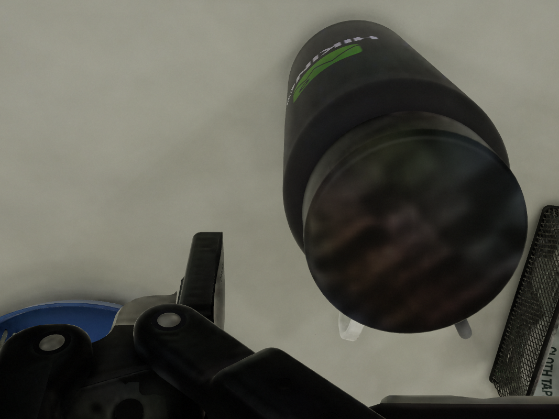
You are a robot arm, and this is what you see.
**Question:** how far the spot at pixel column 45, row 155 from the spot at pixel column 102, row 119
[1] 13.9 in [2] 7.1 in [3] 1.8 in [4] 3.6 in
**Answer:** 3

**Question:** Camera distance of the spot at pixel column 102, row 119?
[1] 65.5 in [2] 8.1 in [3] 32.7 in [4] 16.3 in
**Answer:** 4

**Question:** Which has the larger distance to the camera, the spot at pixel column 110, row 209 or the spot at pixel column 404, row 55?
[1] the spot at pixel column 404, row 55 [2] the spot at pixel column 110, row 209
**Answer:** 2

**Question:** How do the spot at pixel column 45, row 155 and the spot at pixel column 465, row 267 compare, which is closer to the camera?
[1] the spot at pixel column 45, row 155 [2] the spot at pixel column 465, row 267
**Answer:** 2

